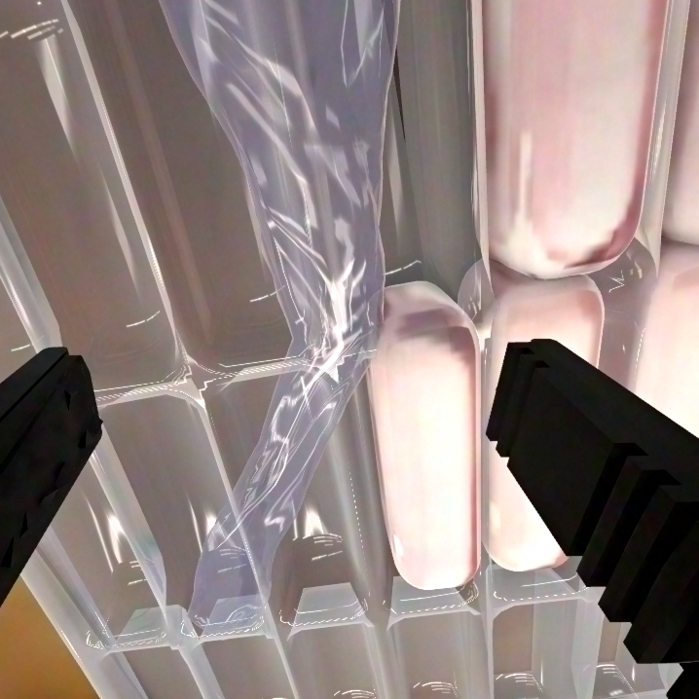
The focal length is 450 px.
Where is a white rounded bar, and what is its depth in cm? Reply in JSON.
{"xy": [422, 465], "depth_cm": 13.7}
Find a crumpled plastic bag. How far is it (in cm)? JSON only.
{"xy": [306, 139], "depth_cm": 9.8}
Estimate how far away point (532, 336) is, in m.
0.117
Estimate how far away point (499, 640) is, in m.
0.226
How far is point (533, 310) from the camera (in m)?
0.116
